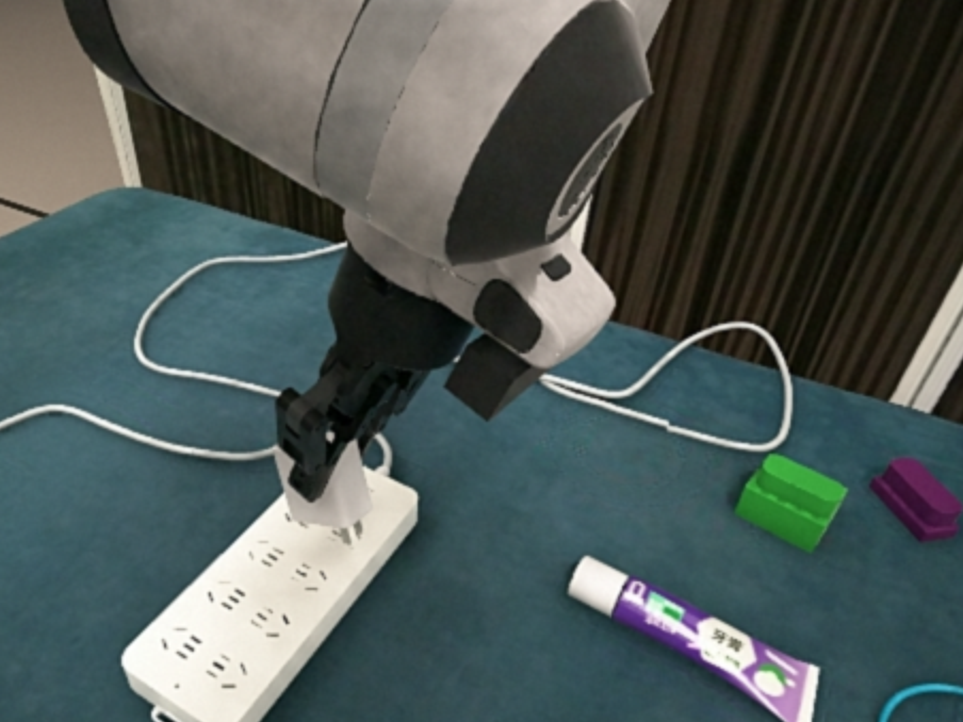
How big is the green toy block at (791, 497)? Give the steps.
Real span ~ 6.0 cm
Edge pixels: (773, 534), (807, 466)
Span in pixels = sqrt((807 - 773)**2 + (534 - 466)**2) = 76 px
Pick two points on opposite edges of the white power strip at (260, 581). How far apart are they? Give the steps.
Real span ~ 9.6 cm
Edge pixels: (228, 549), (321, 642)
Span in pixels = sqrt((321 - 228)**2 + (642 - 549)**2) = 132 px
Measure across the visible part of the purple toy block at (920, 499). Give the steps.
Real span ~ 4.4 cm
Edge pixels: (899, 521), (939, 481)
Span in pixels = sqrt((939 - 899)**2 + (521 - 481)**2) = 57 px
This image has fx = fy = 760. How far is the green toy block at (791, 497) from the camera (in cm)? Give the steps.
Depth = focal length * real span / span in pixels = 760 * 6.0 / 76 = 60.0 cm
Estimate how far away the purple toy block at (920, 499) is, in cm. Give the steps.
Depth = focal length * real span / span in pixels = 760 * 4.4 / 57 = 58.7 cm
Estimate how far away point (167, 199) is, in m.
1.075
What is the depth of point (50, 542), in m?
0.585
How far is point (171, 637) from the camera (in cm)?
48.7
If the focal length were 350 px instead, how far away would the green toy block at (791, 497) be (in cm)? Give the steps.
Depth = focal length * real span / span in pixels = 350 * 6.0 / 76 = 27.6 cm
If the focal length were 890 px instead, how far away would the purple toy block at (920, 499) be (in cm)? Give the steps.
Depth = focal length * real span / span in pixels = 890 * 4.4 / 57 = 68.7 cm
